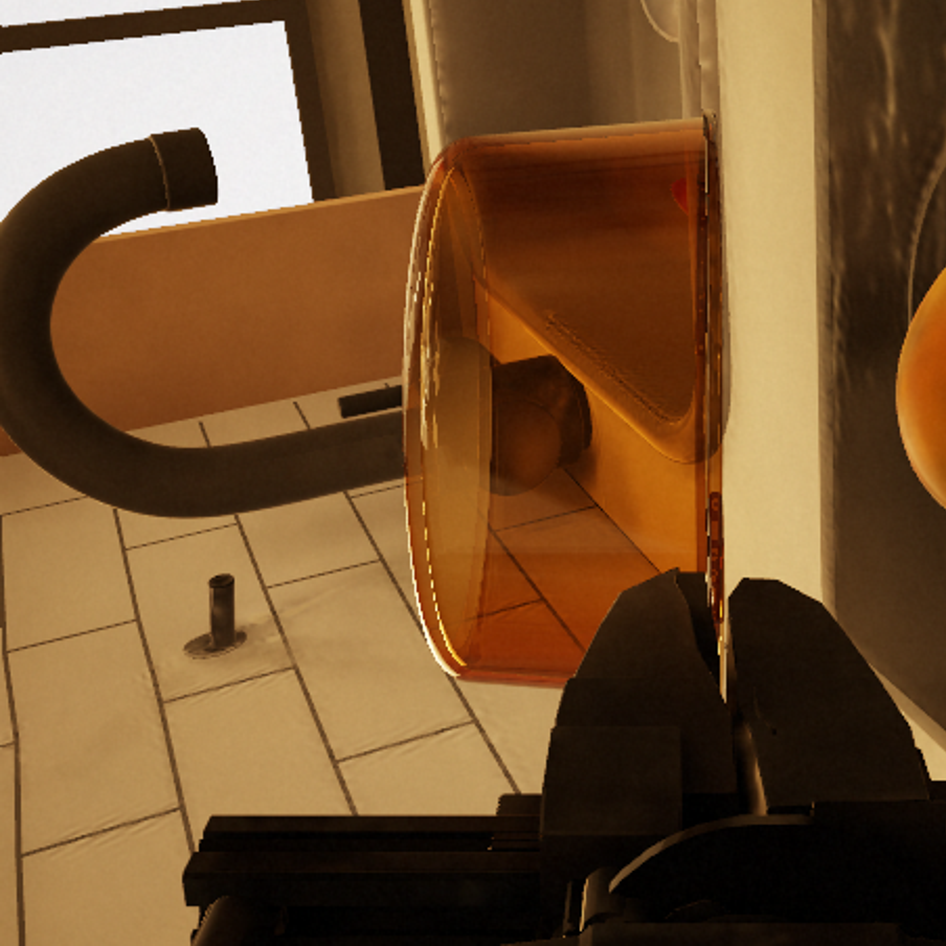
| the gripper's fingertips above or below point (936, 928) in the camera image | above |
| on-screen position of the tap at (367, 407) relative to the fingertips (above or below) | above |
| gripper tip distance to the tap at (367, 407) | 13 in |
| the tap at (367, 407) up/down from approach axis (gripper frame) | down: 3 in |
